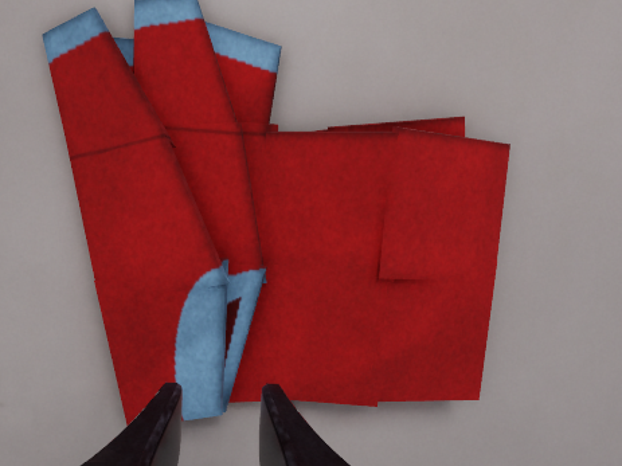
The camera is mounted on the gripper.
Q: Depth estimate for the spot at pixel 329,390, please. Answer in cm. Answer in JSON.
A: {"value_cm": 20.3}
Q: Depth estimate for the folded shirt at 402,275, please. Answer in cm. Answer in JSON.
A: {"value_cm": 20.5}
Q: Depth estimate for the spot at pixel 413,329, please. Answer in cm. Answer in JSON.
A: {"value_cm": 21.4}
Q: Depth estimate for the spot at pixel 391,143, please. Answer in cm. Answer in JSON.
A: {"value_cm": 19.9}
Q: Depth estimate for the spot at pixel 257,117, please. Answer in cm. Answer in JSON.
A: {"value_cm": 19.2}
Q: Depth estimate for the spot at pixel 118,58, please. Answer in cm. Answer in JSON.
A: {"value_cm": 15.9}
